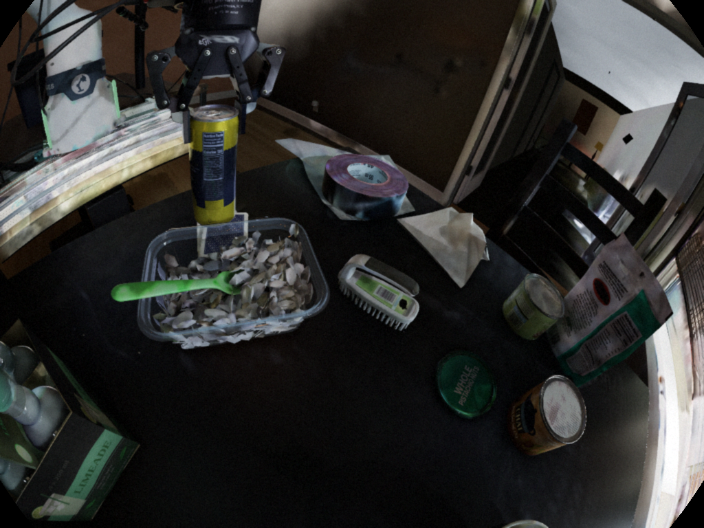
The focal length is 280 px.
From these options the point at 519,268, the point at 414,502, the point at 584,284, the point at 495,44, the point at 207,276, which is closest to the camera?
the point at 414,502

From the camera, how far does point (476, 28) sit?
4.236 feet

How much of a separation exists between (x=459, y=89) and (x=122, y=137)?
196.1cm

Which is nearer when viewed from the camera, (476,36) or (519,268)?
(519,268)

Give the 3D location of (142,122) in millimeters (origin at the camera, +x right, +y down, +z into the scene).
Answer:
(-431, -292, 423)

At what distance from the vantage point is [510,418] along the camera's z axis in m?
0.266

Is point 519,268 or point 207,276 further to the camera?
point 519,268

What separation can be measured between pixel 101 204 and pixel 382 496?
0.634m

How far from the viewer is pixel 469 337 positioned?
35.1 centimetres

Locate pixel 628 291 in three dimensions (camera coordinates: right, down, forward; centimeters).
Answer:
(34.5, 3.4, 23.6)

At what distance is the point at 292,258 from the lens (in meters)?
0.311

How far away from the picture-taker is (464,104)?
1.647 meters

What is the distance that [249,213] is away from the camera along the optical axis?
42.3cm

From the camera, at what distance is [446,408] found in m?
0.273

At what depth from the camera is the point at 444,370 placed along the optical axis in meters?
0.303

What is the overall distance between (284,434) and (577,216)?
2.990 feet

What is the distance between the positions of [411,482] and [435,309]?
224 mm
